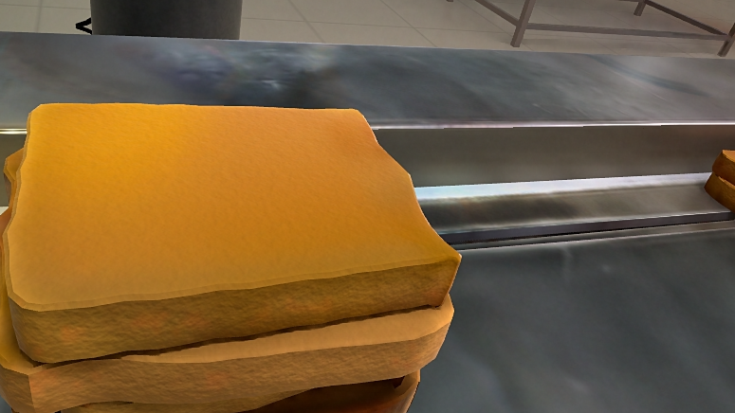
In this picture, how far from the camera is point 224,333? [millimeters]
101mm
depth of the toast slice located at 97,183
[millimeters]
110mm
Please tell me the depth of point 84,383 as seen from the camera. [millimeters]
97mm
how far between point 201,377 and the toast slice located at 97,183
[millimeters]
42mm
